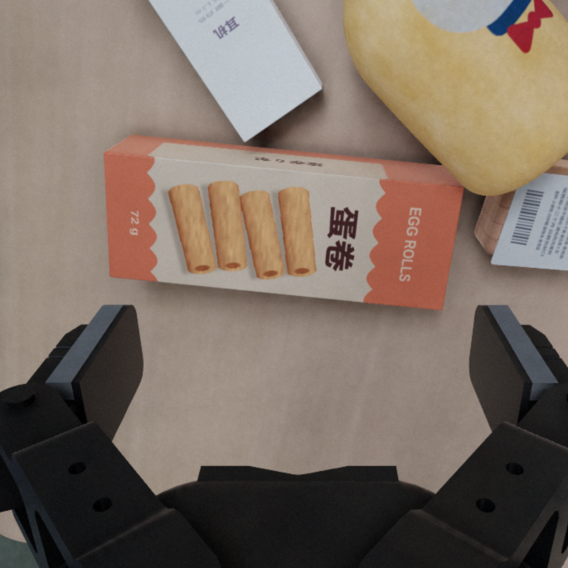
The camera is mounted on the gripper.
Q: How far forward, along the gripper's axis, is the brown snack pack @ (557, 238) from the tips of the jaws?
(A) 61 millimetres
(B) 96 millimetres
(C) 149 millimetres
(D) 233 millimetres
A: (D) 233 millimetres
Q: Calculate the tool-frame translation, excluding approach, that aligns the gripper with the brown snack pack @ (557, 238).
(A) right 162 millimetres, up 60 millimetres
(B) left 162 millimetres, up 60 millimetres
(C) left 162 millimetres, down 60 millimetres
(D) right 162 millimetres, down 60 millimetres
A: (D) right 162 millimetres, down 60 millimetres
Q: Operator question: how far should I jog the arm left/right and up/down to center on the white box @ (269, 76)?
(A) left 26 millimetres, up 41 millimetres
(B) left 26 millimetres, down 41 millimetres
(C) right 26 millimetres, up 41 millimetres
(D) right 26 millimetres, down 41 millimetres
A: (A) left 26 millimetres, up 41 millimetres
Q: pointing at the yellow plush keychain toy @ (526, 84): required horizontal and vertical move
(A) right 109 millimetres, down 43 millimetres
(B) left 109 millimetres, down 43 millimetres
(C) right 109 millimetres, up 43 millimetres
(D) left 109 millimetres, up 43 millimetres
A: (C) right 109 millimetres, up 43 millimetres
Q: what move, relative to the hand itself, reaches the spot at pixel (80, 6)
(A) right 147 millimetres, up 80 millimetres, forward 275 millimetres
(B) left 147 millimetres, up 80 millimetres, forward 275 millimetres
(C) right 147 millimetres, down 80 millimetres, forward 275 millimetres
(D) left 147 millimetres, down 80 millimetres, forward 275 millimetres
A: (B) left 147 millimetres, up 80 millimetres, forward 275 millimetres
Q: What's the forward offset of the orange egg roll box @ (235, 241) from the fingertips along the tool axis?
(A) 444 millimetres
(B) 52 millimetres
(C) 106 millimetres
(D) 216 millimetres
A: (D) 216 millimetres
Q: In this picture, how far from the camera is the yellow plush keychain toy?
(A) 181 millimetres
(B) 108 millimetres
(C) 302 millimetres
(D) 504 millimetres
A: (C) 302 millimetres
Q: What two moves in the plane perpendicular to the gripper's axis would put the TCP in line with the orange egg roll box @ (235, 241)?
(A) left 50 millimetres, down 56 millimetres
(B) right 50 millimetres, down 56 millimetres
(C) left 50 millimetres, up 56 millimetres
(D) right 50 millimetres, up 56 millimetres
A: (A) left 50 millimetres, down 56 millimetres
